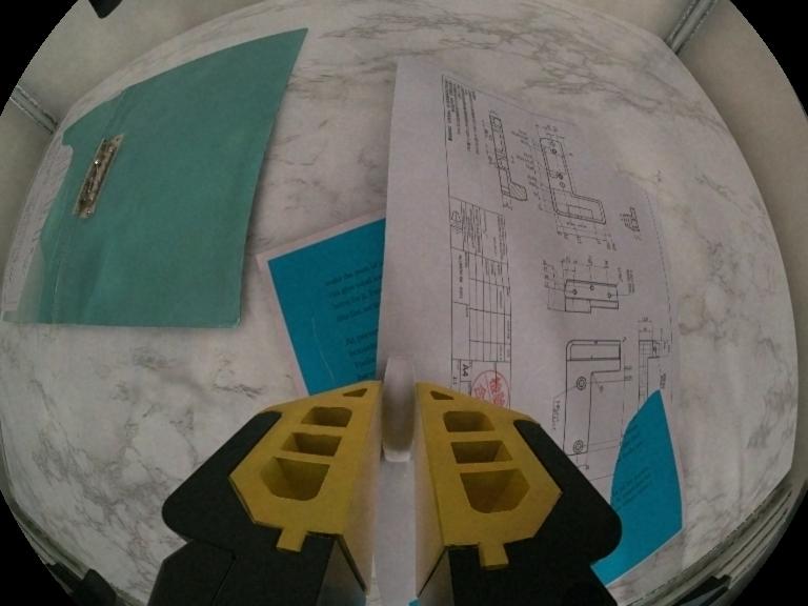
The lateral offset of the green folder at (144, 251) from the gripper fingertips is 7 inches left.
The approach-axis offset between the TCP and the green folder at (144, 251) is 3 inches.
